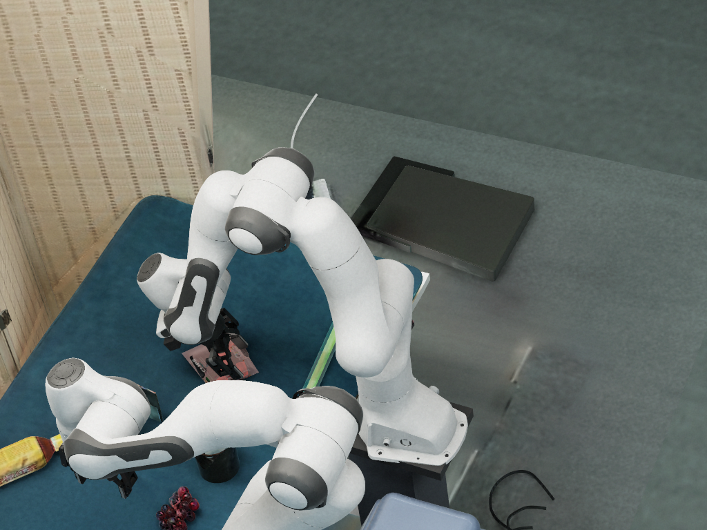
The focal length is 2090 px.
**Question:** What is the distance between the yellow drink bottle located at column 31, row 455 and the black cup located at column 221, row 473, measured point to point? Measure in centimeters. Reply in plain English.
**Answer:** The estimated distance from the black cup located at column 221, row 473 to the yellow drink bottle located at column 31, row 455 is 39 cm.

**Question:** How far back from the lens is the yellow drink bottle located at column 31, row 455? Measure in centimeters. Reply in plain English.
**Answer:** The estimated depth of the yellow drink bottle located at column 31, row 455 from the camera is 420 cm.

**Question:** Looking at this photo, what's the depth of the black cup located at column 221, row 473? Measure in centimeters. Reply in plain English.
**Answer:** In camera coordinates, the black cup located at column 221, row 473 has a depth of 415 cm.

**Question:** Find the distance between the surface at column 130, row 254 and the camera. Measure in centimeters. Reply in plain English.
**Answer:** The distance between the lens and the surface at column 130, row 254 is 461 cm.

